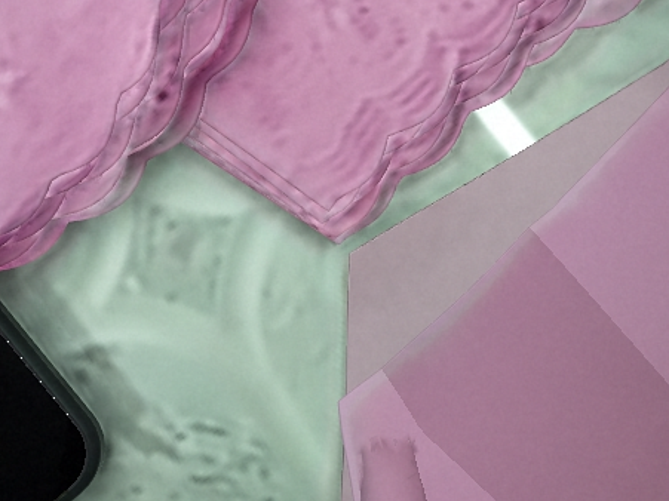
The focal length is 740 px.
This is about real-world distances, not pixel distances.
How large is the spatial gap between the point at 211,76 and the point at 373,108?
3.5cm

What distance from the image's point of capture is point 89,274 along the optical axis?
0.530 feet

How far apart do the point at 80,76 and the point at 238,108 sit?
3.2cm

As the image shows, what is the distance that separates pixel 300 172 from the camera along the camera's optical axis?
154 millimetres

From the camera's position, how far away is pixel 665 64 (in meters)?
0.166

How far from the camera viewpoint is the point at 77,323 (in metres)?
0.161

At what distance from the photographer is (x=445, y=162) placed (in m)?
0.165

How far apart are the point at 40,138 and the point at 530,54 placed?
0.352 feet

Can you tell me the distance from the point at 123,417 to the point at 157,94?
0.230 feet

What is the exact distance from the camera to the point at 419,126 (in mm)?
158

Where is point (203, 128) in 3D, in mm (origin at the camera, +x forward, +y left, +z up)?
(156, 28, 26)

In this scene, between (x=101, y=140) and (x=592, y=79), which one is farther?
(x=592, y=79)

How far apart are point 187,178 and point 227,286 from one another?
0.026 metres

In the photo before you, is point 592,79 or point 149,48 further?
point 592,79

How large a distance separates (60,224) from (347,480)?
0.269 ft

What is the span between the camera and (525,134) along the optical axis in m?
0.166

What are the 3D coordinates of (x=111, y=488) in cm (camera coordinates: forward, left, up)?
(16.1, 4.8, -5.1)

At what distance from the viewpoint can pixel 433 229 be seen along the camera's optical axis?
0.161 metres

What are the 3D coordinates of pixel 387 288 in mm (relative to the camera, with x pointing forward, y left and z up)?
(162, -12, -8)

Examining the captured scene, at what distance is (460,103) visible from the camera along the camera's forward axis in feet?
0.533
